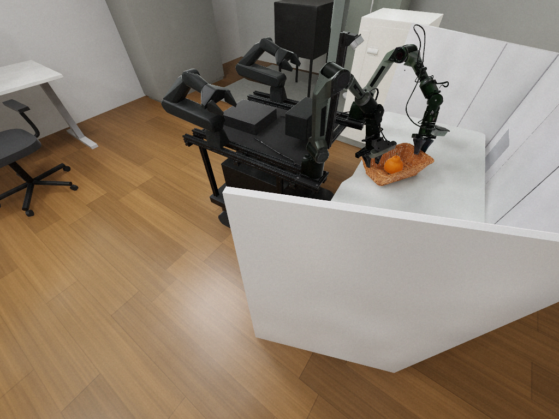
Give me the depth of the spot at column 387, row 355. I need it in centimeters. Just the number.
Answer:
107
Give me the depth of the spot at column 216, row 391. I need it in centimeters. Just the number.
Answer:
121
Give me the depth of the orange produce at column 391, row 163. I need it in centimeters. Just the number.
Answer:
113
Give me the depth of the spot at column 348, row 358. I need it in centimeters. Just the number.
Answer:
125
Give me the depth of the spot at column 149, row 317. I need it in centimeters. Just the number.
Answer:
145
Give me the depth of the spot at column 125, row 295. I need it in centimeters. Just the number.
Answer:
155
